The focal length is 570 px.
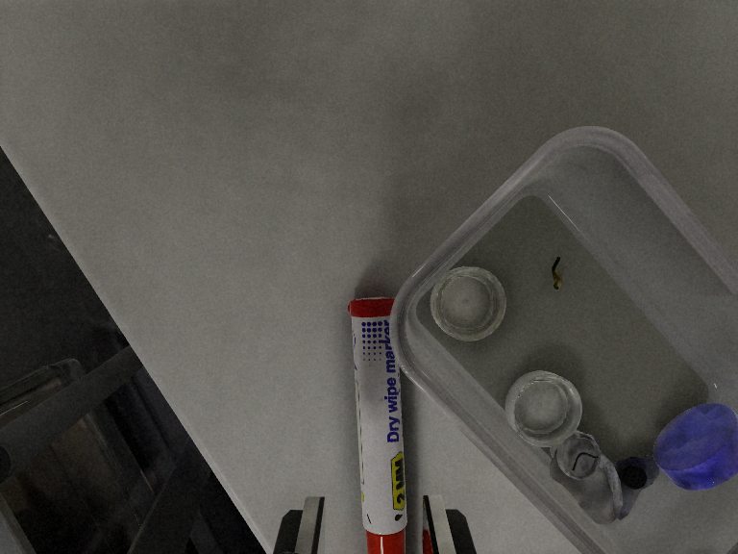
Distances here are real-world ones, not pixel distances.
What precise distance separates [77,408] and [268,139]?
0.48 m

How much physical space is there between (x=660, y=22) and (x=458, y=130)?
0.348 ft

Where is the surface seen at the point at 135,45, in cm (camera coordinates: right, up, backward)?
(-9.4, 9.3, -22.9)

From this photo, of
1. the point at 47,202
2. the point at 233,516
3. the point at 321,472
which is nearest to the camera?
the point at 47,202

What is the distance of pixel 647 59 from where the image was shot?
0.841ft

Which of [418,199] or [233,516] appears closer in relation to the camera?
[418,199]

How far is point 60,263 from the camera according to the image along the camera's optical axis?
107.8 centimetres

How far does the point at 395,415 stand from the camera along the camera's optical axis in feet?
0.77

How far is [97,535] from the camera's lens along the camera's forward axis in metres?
0.89

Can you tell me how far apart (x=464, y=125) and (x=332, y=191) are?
2.55 inches

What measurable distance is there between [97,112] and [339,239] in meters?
0.11

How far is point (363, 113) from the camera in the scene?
0.24 meters

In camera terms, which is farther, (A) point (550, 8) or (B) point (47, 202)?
(A) point (550, 8)

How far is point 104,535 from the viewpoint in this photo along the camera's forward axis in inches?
36.43

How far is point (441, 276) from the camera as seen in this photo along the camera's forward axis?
0.25 metres

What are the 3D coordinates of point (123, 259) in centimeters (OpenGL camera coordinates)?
(-10.1, 0.7, -23.3)

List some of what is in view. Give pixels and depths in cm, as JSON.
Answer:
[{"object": "round cap", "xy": [467, 292], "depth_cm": 24.8}]

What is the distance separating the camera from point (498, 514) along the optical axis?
0.856 ft
